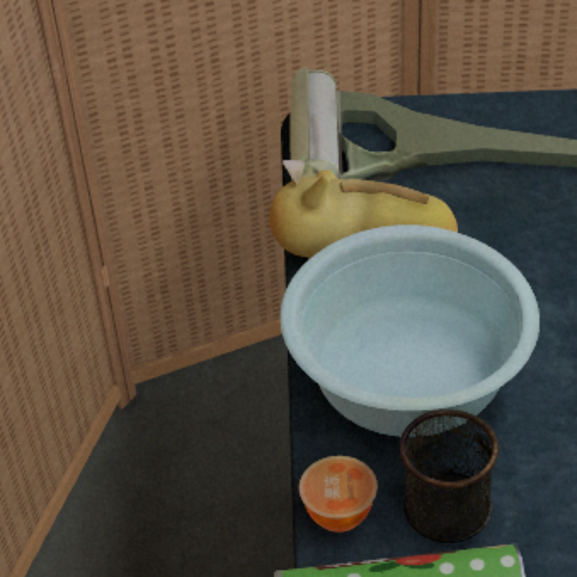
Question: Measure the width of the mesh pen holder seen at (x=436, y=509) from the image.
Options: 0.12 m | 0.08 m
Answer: 0.08 m

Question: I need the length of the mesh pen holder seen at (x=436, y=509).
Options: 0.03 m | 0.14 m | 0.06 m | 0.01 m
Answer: 0.14 m

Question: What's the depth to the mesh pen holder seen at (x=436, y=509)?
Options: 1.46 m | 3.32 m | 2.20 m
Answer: 1.46 m

